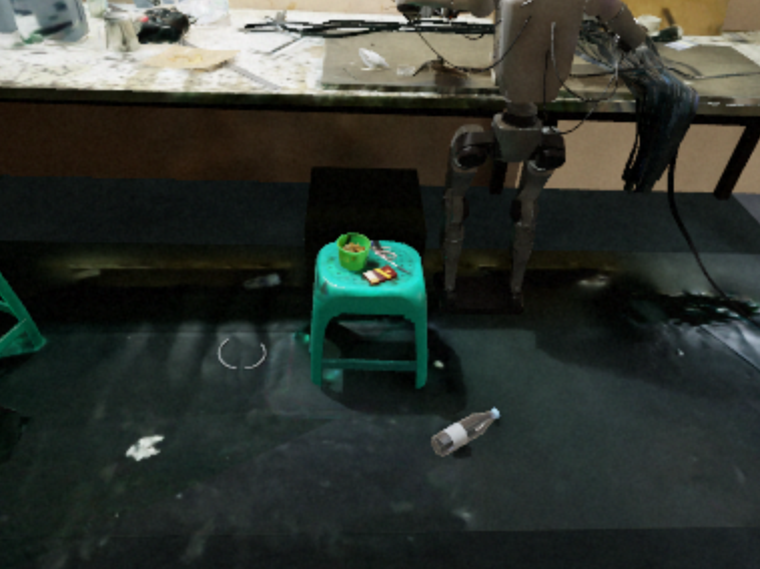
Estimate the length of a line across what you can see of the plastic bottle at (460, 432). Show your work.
True span ≈ 21.9 cm
Edge pixels: (433, 449), (495, 413)
Span in pixels = √((495 − 433)² + (449 − 413)²) = 72 px
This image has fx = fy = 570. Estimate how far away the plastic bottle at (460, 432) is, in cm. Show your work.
Depth = focal length × true span / span in pixels = 570 × 21.9 / 72 = 173.4 cm
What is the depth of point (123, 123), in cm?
248.3
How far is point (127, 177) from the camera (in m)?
2.65
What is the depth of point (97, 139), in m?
2.53
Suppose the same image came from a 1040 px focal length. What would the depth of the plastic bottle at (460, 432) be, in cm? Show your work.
Depth = focal length × true span / span in pixels = 1040 × 21.9 / 72 = 316.3 cm
